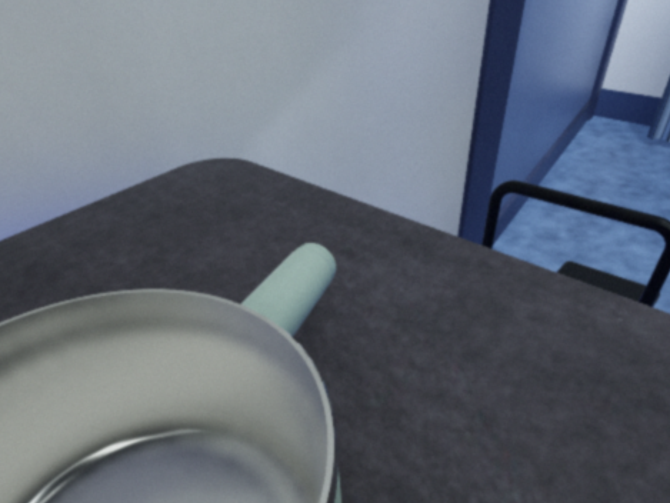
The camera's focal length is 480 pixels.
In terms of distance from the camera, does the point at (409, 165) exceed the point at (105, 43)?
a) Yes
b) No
a)
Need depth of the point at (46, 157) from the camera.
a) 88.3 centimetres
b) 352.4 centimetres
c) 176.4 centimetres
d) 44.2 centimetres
d)
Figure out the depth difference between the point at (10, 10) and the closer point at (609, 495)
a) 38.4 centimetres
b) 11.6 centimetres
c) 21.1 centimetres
c)
